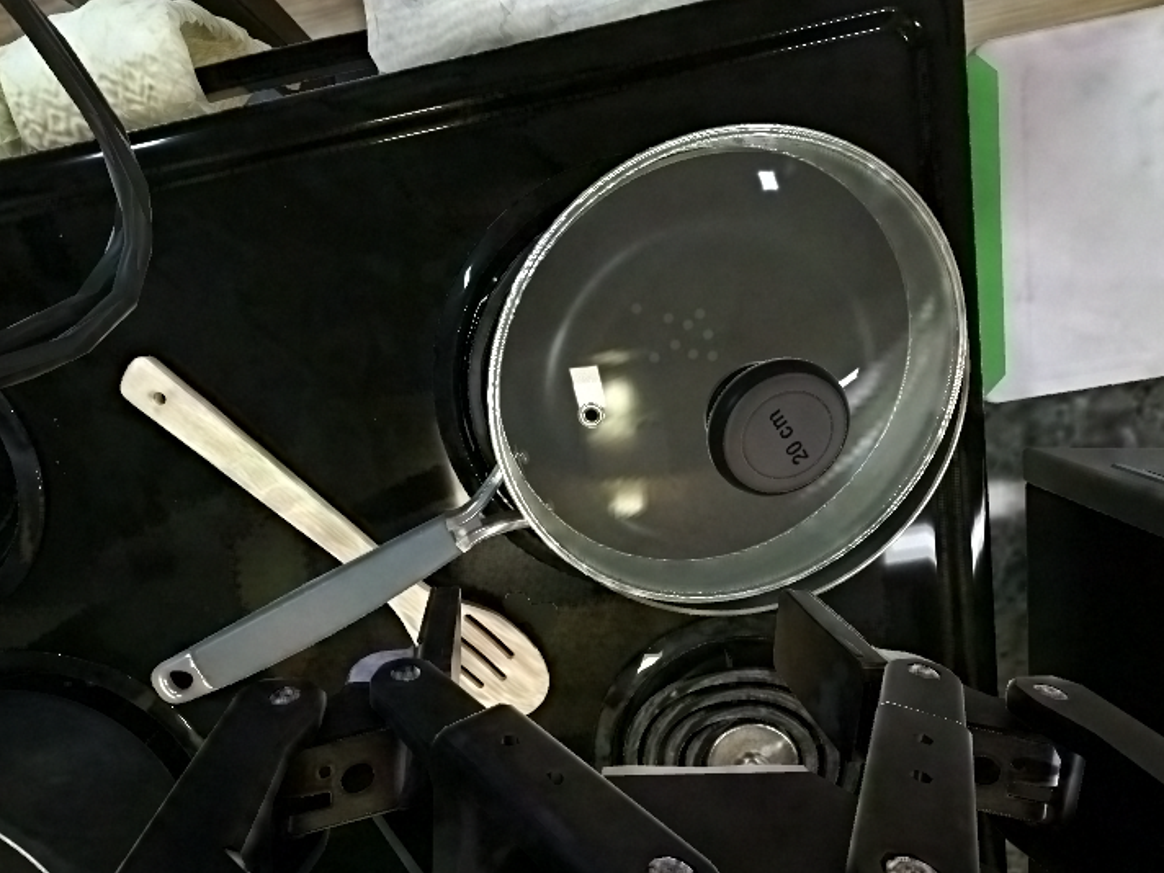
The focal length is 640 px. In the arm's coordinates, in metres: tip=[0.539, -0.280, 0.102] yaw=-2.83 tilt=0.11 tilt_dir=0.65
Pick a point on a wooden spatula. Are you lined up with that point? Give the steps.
Wooden spatula: at (290, 502)
Spot straight below the gripper: (595, 496)
Error right in the picture ≈ -0.166 m
Error up in the picture ≈ -0.036 m
Picture right, in the arm's axes = (cos(yaw), sin(yaw)) = (cos(-2.83), sin(-2.83)) = (-0.952, -0.307)
Picture up, in the arm's axes = (-sin(yaw), cos(yaw)) = (0.307, -0.952)
Move = error right · picture right + error up · picture up = -0.166 · (-0.952, -0.307) + (-0.036) · (0.307, -0.952) = (0.147, 0.085) m
Goal = tip + move = (0.539, -0.280) + (0.147, 0.085) = (0.686, -0.195) m
Distance to move = √(0.147² + 0.085²) = 0.170 m
Lined up (within 0.02 m)? 0.170 ≥ 0.02, so no
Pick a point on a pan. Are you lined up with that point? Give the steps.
Pan: at (265, 630)
Spot straight below the gripper: (595, 496)
Error right in the picture ≈ -0.139 m
Error up in the picture ≈ -0.063 m
Picture right, in the arm's axes = (cos(yaw), sin(yaw)) = (cos(-2.83), sin(-2.83)) = (-0.952, -0.307)
Picture up, in the arm's axes = (-sin(yaw), cos(yaw)) = (0.307, -0.952)
Move = error right · picture right + error up · picture up = -0.139 · (-0.952, -0.307) + (-0.063) · (0.307, -0.952) = (0.113, 0.103) m
Goal = tip + move = (0.539, -0.280) + (0.113, 0.103) = (0.652, -0.177) m
Distance to move = √(0.113² + 0.103²) = 0.153 m
Lined up (within 0.02 m)? 0.153 ≥ 0.02, so no
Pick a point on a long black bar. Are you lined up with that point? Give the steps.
Long black bar: at (250, 74)
Spot straight below the gripper: (595, 496)
Error right in the picture ≈ -0.216 m
Error up in the picture ≈ 0.210 m
Picture right, in the arm's axes = (cos(yaw), sin(yaw)) = (cos(-2.83), sin(-2.83)) = (-0.952, -0.307)
Picture up, in the arm's axes = (-sin(yaw), cos(yaw)) = (0.307, -0.952)
Move = error right · picture right + error up · picture up = -0.216 · (-0.952, -0.307) + 0.210 · (0.307, -0.952) = (0.270, -0.134) m
Goal = tip + move = (0.539, -0.280) + (0.270, -0.134) = (0.809, -0.414) m
Distance to move = √(0.270² + (-0.134)²) = 0.301 m
Lined up (within 0.02 m)? 0.301 ≥ 0.02, so no
